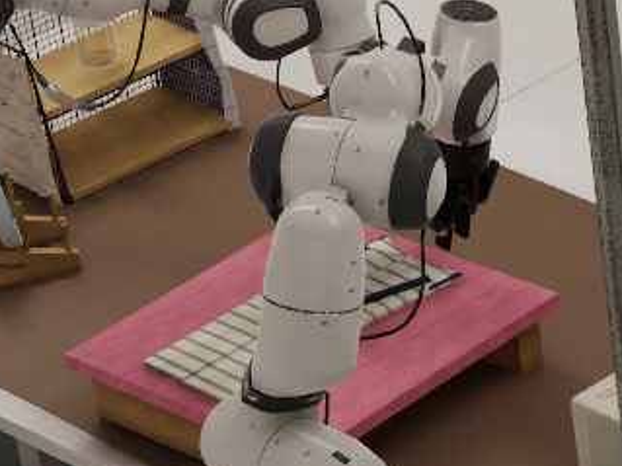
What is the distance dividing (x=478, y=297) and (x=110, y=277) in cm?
61.5

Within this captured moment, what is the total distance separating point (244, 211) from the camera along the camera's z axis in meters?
4.969

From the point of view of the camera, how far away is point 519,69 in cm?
525.2

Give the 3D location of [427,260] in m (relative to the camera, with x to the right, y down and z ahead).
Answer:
(0.150, 0.035, 4.576)

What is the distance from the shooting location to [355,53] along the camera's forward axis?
4.181m

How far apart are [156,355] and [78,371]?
0.112m

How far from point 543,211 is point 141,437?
708 mm

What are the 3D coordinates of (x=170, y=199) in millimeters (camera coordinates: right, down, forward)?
(-198, -47, 5031)

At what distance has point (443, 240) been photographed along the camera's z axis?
4473mm

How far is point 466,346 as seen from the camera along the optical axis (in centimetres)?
437.2

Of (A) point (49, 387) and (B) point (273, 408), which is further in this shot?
(A) point (49, 387)

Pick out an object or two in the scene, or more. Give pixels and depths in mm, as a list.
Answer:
- wooden dish rack [41, 229]: 4963 mm

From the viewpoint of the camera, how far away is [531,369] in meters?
4.491

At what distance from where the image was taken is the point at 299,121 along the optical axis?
12.745 ft

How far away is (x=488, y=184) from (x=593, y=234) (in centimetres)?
34.2

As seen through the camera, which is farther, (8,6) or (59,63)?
(59,63)

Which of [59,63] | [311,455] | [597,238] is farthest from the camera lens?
[59,63]

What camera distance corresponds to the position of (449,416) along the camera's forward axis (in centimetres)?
441.8
